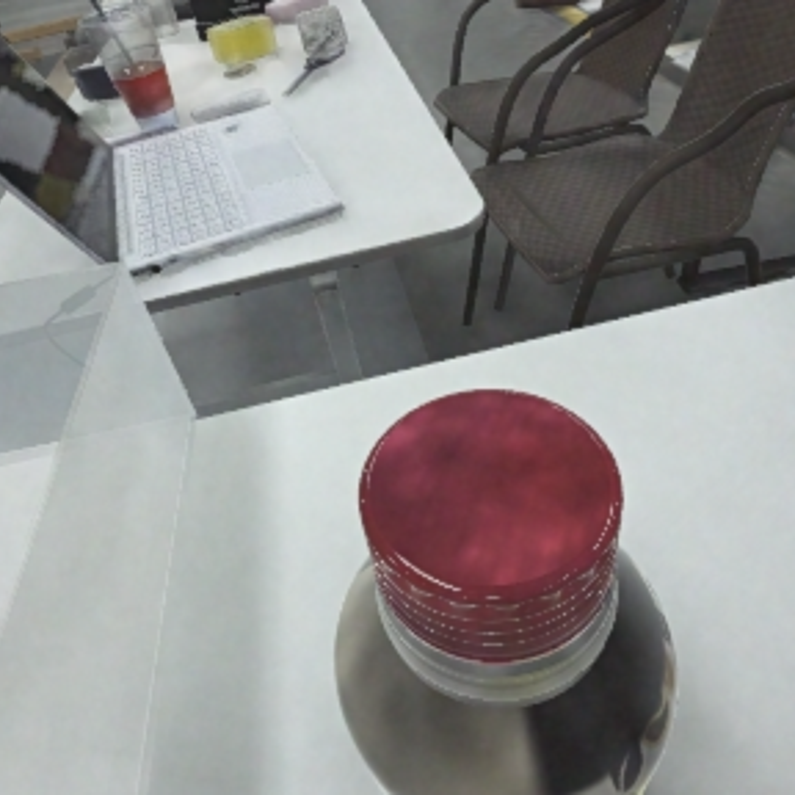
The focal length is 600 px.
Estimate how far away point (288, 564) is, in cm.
23.2
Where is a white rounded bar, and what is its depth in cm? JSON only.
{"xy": [263, 95], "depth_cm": 91.2}
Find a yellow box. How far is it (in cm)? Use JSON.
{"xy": [247, 37], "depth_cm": 108.6}
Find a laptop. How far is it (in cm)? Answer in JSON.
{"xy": [86, 194], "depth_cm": 65.9}
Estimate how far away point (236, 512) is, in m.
0.25
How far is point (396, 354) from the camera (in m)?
1.52
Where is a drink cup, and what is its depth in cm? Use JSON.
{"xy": [111, 37], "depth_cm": 81.2}
